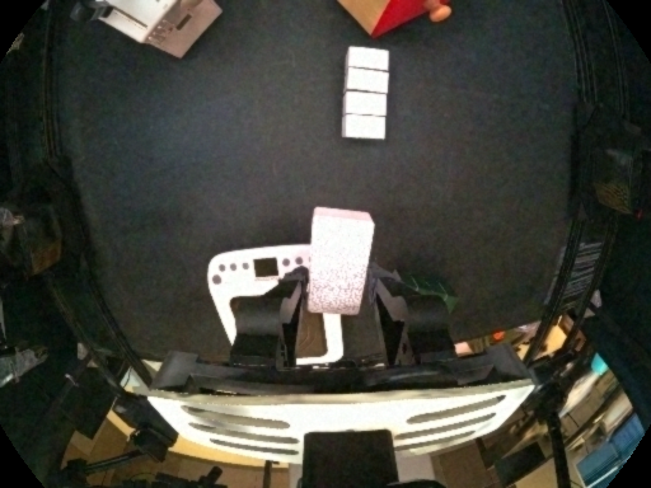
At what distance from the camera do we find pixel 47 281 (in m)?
0.30

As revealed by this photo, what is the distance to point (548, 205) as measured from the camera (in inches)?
11.23

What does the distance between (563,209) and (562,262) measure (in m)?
0.11

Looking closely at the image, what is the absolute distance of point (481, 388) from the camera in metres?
0.06

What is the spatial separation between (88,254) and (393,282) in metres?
0.43

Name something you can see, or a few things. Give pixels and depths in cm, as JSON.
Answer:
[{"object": "white sushi slice", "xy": [379, 81], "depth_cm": 19.8}, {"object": "white speckled block", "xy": [341, 228], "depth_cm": 15.2}]

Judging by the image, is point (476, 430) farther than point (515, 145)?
No

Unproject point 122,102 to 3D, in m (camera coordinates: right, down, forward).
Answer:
(-0.256, -0.179, 0.217)

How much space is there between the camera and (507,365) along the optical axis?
0.08 meters

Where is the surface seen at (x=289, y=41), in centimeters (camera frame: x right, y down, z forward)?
(-3.8, -21.2, 20.8)

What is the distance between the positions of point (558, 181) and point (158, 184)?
1.854ft

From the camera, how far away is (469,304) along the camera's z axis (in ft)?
1.15

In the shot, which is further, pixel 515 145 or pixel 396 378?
pixel 515 145

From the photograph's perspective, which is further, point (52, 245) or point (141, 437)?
point (141, 437)

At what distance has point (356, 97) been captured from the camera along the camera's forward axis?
0.668ft

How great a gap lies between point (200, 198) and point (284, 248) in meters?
0.12

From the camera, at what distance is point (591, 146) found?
8.26 inches

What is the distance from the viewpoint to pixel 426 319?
0.10 m
